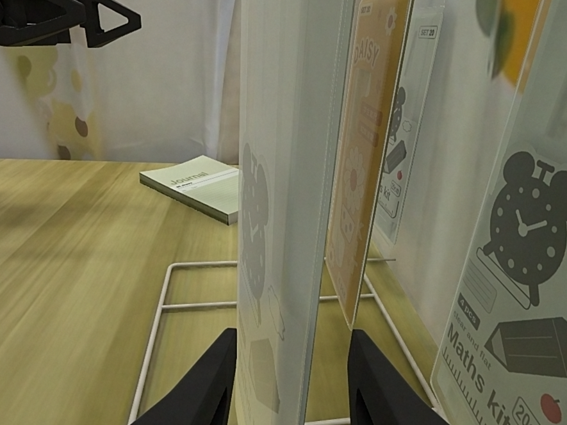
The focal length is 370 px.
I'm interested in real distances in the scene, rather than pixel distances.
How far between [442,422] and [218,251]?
38.6 cm

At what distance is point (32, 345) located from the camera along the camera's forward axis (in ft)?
1.00

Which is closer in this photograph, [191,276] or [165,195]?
[191,276]

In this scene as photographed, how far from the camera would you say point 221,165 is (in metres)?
0.65

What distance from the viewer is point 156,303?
0.35 m

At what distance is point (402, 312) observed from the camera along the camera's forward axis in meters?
0.36

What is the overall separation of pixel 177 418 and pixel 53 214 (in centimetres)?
51.1

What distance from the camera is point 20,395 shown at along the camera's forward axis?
0.882 feet

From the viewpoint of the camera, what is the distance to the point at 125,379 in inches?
11.15

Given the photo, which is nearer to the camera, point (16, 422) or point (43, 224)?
point (16, 422)

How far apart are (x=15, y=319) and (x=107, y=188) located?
0.28m

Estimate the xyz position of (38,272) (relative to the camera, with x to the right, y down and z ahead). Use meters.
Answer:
(-0.245, 0.059, 0.387)

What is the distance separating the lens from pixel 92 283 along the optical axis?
0.38 m

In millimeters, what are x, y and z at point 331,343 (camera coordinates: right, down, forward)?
(42, 110, 322)

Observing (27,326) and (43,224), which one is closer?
(27,326)

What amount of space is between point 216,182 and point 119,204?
141 millimetres

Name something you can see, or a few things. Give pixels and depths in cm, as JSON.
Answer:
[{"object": "orange ruler set packet", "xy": [380, 40], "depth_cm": 19.7}, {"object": "pale green notebook", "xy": [216, 179], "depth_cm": 59.3}]

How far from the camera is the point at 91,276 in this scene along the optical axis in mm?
385
